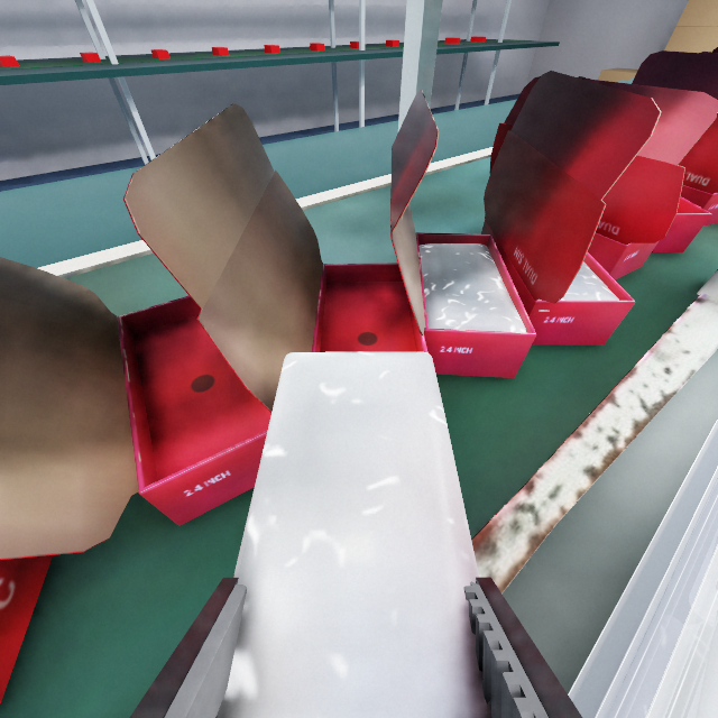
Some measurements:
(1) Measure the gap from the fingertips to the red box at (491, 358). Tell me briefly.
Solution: Measured at the fingertips, my distance to the red box at (491, 358) is 18.1 cm.
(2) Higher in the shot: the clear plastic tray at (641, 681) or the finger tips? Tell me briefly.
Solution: In the shot, the finger tips appear higher than the clear plastic tray at (641, 681).
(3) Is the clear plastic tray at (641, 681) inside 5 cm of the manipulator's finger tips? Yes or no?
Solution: No.
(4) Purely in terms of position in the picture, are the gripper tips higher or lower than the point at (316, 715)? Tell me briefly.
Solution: In the picture, the gripper tips appear higher than the point at (316, 715).
